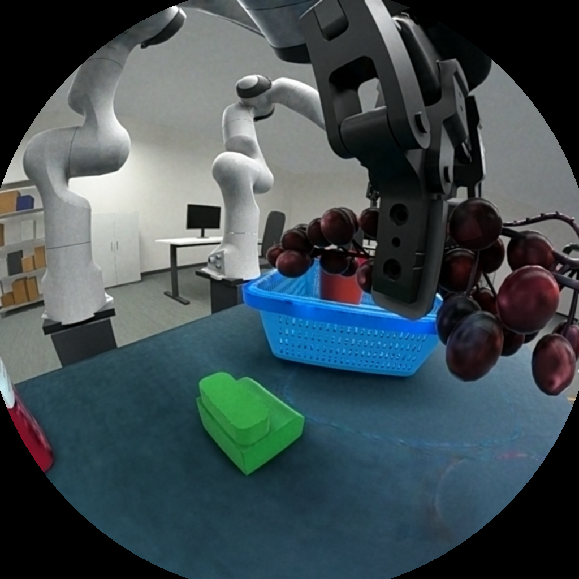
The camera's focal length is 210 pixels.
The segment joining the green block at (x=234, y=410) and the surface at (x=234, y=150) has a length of 0.709 metres.
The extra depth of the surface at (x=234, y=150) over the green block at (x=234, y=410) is 0.451 metres.
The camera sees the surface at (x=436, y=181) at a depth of 0.040 metres.
